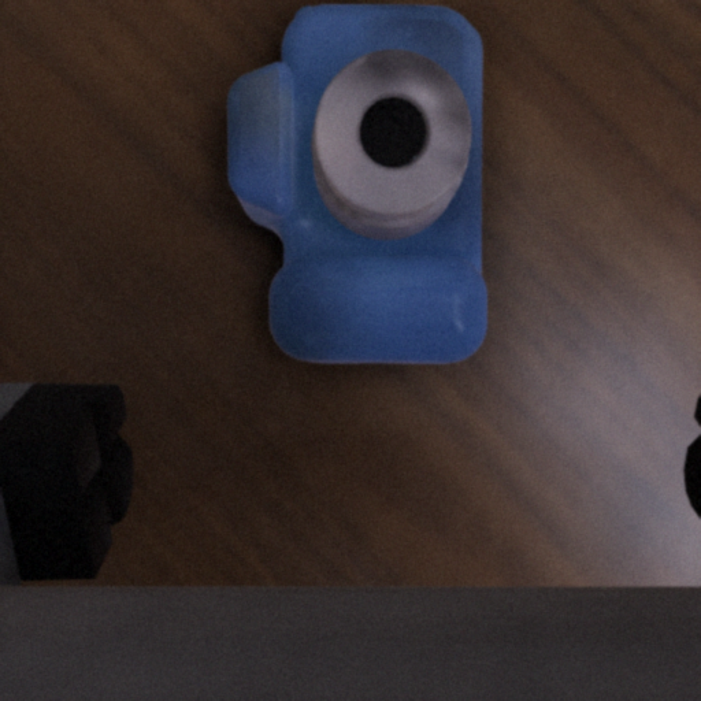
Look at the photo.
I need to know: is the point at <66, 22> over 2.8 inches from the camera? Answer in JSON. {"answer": true}
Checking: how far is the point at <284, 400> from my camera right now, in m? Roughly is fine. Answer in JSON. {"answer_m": 0.17}
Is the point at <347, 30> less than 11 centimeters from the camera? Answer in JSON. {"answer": false}
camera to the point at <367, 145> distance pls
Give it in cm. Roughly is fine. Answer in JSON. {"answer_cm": 13}
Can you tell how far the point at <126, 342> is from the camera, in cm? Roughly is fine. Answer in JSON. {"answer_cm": 17}
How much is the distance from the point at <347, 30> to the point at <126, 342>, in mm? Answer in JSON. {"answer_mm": 83}
